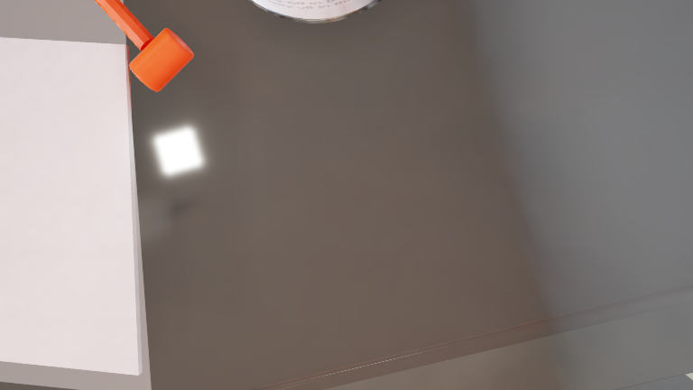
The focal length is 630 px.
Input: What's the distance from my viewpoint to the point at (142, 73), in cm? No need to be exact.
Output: 14 cm
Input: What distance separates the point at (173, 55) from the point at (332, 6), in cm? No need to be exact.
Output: 4 cm
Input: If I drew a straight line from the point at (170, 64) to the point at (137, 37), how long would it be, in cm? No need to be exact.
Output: 1 cm
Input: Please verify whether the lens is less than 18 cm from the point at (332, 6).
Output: Yes
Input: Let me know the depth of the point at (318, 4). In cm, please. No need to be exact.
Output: 13 cm
